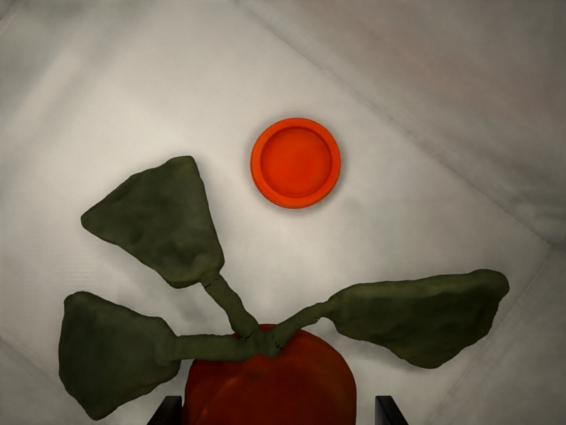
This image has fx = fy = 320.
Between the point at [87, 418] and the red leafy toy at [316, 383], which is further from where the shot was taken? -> The point at [87, 418], by depth.
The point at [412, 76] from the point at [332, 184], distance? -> I get 6.5cm.
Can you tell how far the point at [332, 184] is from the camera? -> The camera is 17.9cm from the point at [332, 184].
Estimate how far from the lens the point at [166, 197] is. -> Its depth is about 16.5cm.
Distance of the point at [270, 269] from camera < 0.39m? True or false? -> true
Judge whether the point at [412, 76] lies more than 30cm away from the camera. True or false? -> false
